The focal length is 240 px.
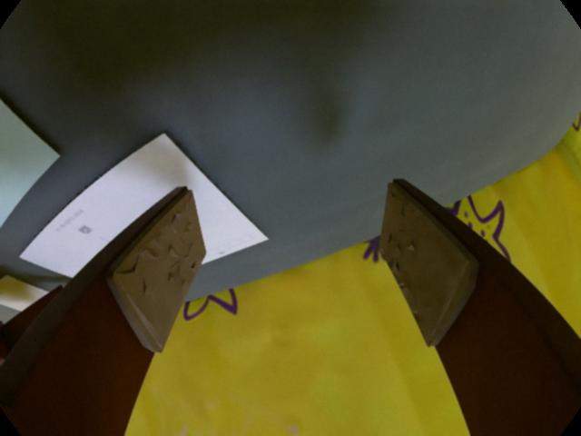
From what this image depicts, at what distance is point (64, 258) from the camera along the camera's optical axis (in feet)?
0.318

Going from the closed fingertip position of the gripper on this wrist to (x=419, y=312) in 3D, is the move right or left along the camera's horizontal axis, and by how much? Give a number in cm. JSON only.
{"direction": "right", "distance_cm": 2.8}

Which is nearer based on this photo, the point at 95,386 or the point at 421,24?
the point at 95,386

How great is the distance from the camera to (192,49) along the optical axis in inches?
1.83

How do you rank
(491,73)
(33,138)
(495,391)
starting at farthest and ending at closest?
(491,73), (33,138), (495,391)

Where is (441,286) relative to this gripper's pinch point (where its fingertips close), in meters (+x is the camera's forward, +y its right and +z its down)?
(-0.032, 0.027, 0.012)

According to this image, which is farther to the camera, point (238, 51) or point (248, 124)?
point (248, 124)

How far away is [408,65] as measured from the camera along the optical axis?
0.066 meters

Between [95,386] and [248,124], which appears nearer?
[95,386]

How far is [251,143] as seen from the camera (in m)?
0.082

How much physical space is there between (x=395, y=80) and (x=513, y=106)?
0.110 m

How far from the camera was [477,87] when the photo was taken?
3.07 inches

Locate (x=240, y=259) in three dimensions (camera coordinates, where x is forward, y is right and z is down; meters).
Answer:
(0.170, -0.037, 0.030)

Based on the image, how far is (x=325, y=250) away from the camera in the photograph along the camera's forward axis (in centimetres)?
20.6

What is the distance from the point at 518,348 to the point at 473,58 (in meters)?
0.107

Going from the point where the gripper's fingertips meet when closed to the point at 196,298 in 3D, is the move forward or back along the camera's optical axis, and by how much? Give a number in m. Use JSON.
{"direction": "forward", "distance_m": 0.164}

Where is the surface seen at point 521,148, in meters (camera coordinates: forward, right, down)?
(0.149, 0.227, -0.068)

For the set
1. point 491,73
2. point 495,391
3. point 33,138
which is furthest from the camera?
point 491,73

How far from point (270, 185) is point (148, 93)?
6.6 centimetres

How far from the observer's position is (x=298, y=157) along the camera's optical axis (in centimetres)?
9.5

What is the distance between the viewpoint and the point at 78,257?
101 millimetres

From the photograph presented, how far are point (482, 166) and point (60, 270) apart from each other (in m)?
0.334

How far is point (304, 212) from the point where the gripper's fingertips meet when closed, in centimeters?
6.8

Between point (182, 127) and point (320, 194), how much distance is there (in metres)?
0.079

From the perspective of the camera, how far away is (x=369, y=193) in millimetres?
139

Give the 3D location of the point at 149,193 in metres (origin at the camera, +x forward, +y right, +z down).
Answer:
(0.083, -0.056, -0.010)

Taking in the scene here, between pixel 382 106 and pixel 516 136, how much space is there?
0.162 m
